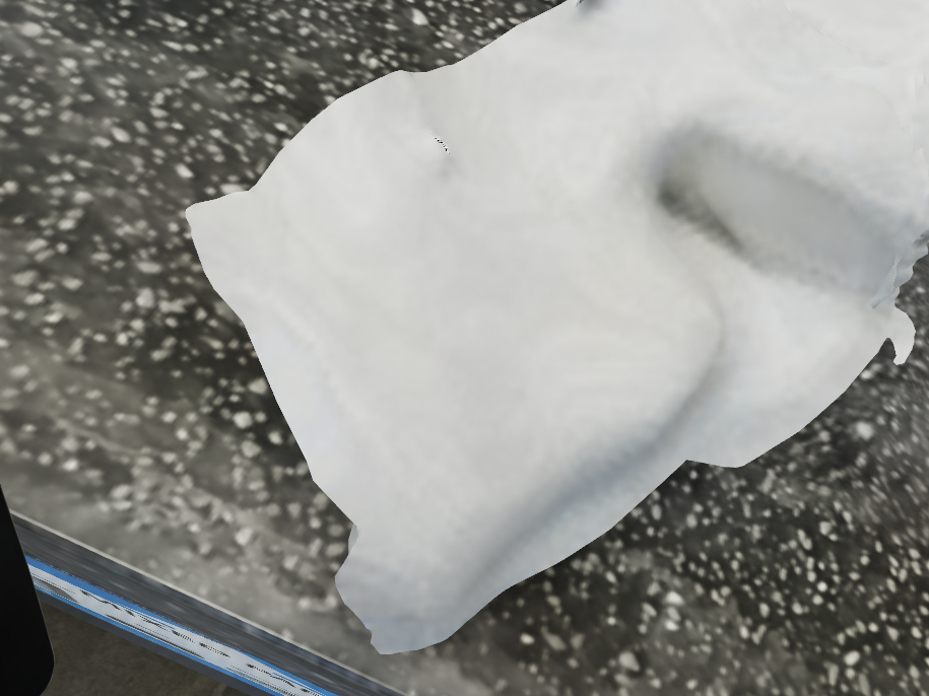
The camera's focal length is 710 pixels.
**Question:** lateral/vertical alignment correction for the white paper trash near (629, 196)
[a] right: 0 in and up: 1 in
[b] right: 0 in and down: 1 in
**Answer:** a

**Question:** How much do the fingers need to go left or right to get in line with the surface at (856, 310)?
[a] left: 2 in
[b] right: 2 in
**Answer:** b

**Question:** From the tips of the fingers, how far forward along the approach axis is the white paper trash near (629, 196)?
[a] 2 in
[b] 1 in
[c] 4 in
**Answer:** b

**Question:** up/down in my cam frame to face the surface at (749, 575)
[a] down
[b] up
**Answer:** a

**Question:** Is the surface at (749, 575) still farther away than 3 in along the line the tool tip is pointing?
[a] No
[b] Yes
**Answer:** a

**Question:** Tell me which way, left or right, the TCP should go for the surface at (749, 575).
[a] left
[b] right
**Answer:** b

